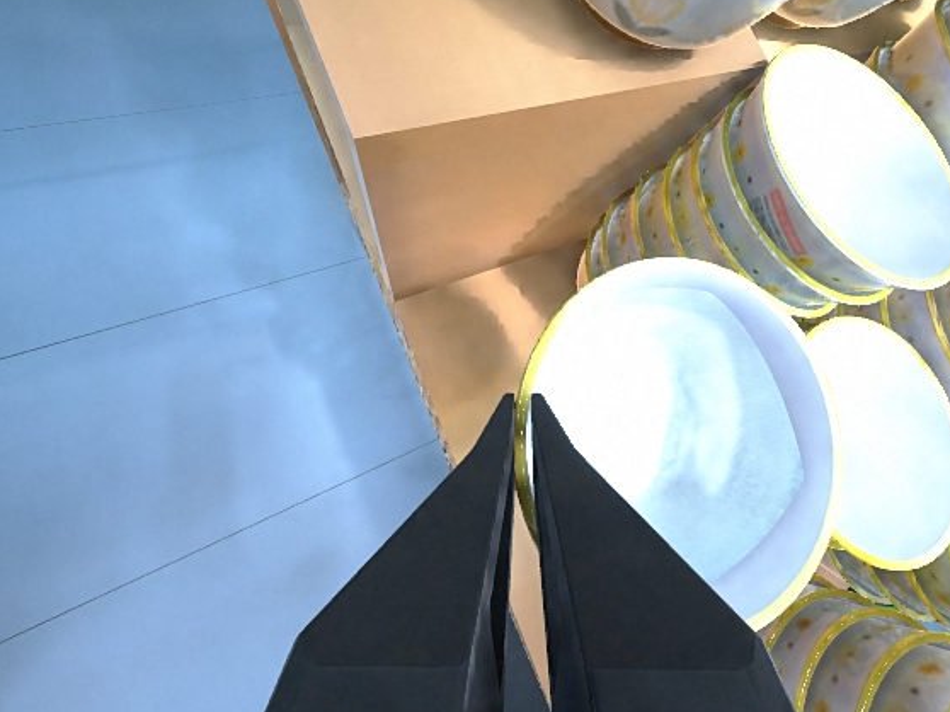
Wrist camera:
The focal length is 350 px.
### Along the gripper frame's vertical axis, how far is the white bowl located at (829, 178) from where the gripper points? Tell me briefly.
Should be 0.047 metres up.

### Could you tell me how far to the left or right the white bowl located at (829, 178) is from the fingers? Tell me briefly.
Best guess: 0.177 metres to the right.

### How far forward, along the gripper's axis, is the white bowl located at (829, 178) from the tips of the jaws? Tell me briefly.
The white bowl located at (829, 178): 0.137 metres.

